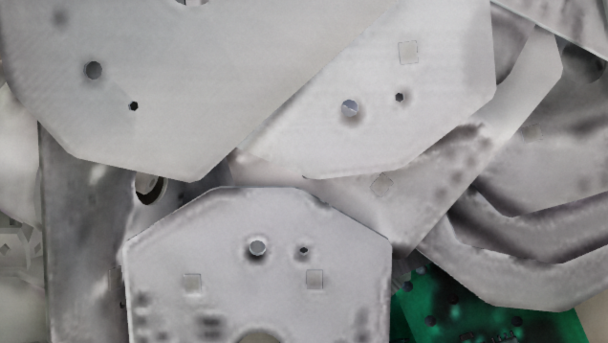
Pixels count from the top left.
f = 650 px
- depth reading for the point at <275, 159> (centimeters): 10.1
- depth reading for the point at <479, 181> (centimeters): 11.7
- depth reading for the point at <23, 262> (centimeters): 12.0
- greater camera distance (the point at <50, 227>, the point at <403, 313>): point at <403, 313>
- the point at <541, 76> camera range (centimeters): 11.2
- the point at <463, 259> depth value (centimeters): 12.0
